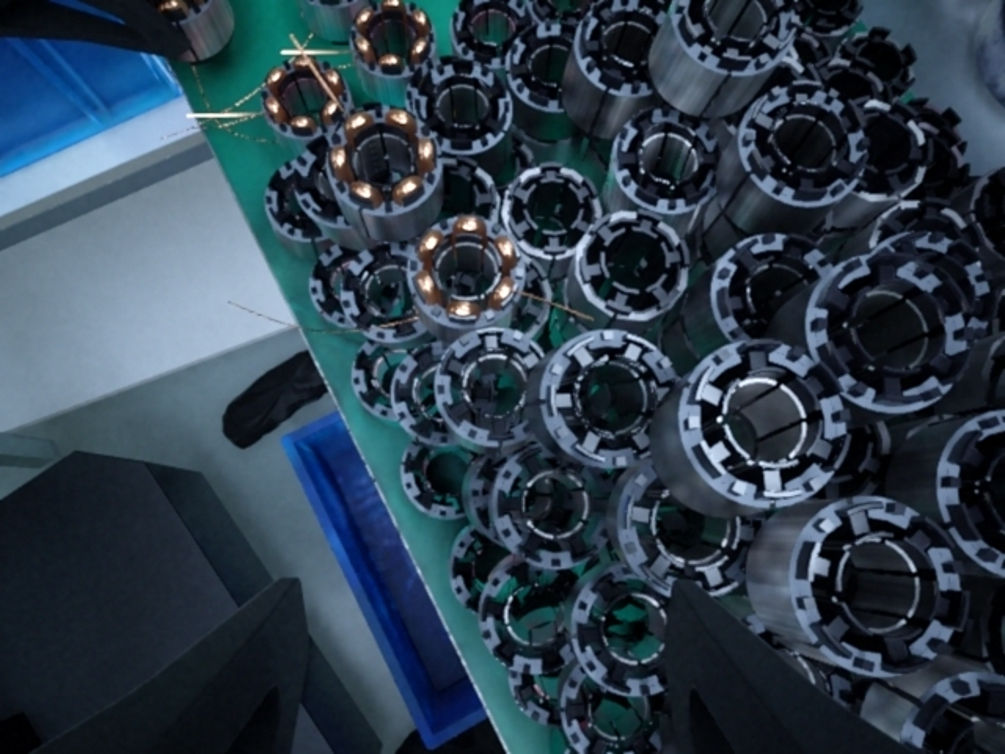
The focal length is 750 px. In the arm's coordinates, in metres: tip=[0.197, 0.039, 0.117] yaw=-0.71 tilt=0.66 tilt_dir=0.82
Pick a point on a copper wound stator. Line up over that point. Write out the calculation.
Copper wound stator: pixel (443, 242)
Where the gripper would land: (475, 557)
Gap right in the picture ~ -0.012 m
Gap up in the picture ~ 0.098 m
Picture right, in the arm's axes = (cos(yaw), sin(yaw)) = (cos(-0.71), sin(-0.71)) = (0.758, -0.652)
Picture up, in the arm's axes = (-sin(yaw), cos(yaw)) = (0.652, 0.758)
Move = gap right * picture right + gap up * picture up = -0.012 * (0.758, -0.652) + 0.098 * (0.652, 0.758) = (0.055, 0.082) m
Goal = tip + move = (0.197, 0.039) + (0.055, 0.082) = (0.252, 0.121) m
Length of the move = sqrt(0.055**2 + 0.082**2) = 0.099 m
Already lined up (within 0.02 m)? 0.099 >= 0.02, so no
